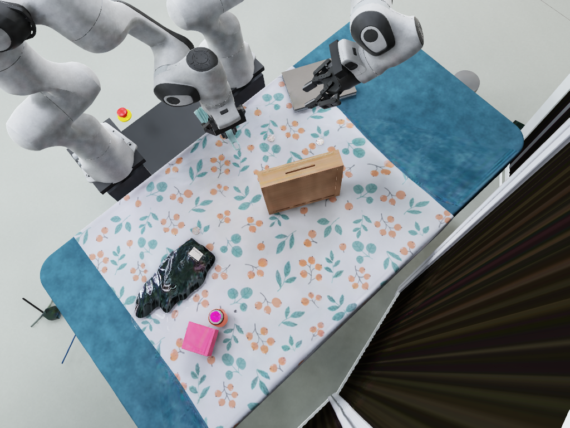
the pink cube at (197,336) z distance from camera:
119.0 centimeters.
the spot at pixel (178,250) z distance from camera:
132.2 centimeters.
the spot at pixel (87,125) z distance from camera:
121.3 centimeters.
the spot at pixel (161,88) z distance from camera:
106.8 centimeters.
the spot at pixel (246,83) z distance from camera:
149.7 centimeters.
